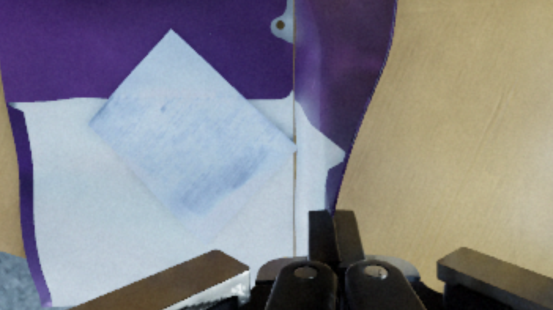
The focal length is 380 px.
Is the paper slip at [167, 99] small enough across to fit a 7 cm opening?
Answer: No.
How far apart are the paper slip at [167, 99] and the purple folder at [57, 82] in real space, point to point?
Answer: Measured point to point, the paper slip at [167, 99] and the purple folder at [57, 82] are 8.8 cm apart.
